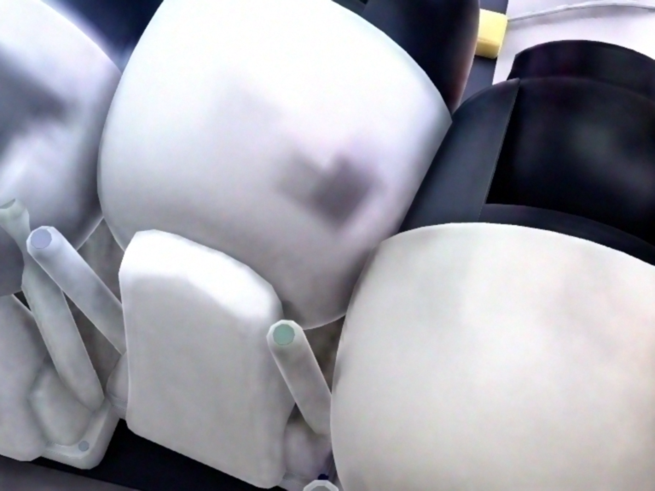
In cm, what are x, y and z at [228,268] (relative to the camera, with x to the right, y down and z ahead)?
(-2.9, 0.7, 26.4)

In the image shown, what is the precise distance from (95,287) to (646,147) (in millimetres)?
180

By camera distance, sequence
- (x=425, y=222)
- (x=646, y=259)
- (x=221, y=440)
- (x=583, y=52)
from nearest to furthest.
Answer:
(x=646, y=259)
(x=425, y=222)
(x=583, y=52)
(x=221, y=440)

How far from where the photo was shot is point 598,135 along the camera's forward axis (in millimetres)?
264

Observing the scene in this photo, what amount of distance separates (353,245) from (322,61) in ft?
0.177

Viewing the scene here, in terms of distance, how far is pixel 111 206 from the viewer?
0.920ft

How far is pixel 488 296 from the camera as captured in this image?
0.754 feet

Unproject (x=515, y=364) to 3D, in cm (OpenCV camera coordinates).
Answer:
(4.6, 2.9, 22.1)

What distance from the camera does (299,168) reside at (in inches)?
10.02

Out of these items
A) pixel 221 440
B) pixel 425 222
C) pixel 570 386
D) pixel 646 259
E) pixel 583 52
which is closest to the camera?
pixel 570 386

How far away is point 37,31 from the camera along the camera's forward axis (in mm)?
273

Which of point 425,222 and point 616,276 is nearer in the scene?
point 616,276

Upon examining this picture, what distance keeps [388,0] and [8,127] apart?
0.398 ft

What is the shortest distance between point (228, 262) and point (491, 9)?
12.08 inches

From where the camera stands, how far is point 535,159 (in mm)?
265

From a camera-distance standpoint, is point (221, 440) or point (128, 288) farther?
point (221, 440)

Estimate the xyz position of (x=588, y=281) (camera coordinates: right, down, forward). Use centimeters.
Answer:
(6.5, 0.9, 22.7)

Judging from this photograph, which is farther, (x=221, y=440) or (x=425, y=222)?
(x=221, y=440)

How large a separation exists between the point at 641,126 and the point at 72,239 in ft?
0.601

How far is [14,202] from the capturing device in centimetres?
27.1

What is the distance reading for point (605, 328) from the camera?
223 millimetres

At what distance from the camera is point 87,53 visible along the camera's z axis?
284 millimetres
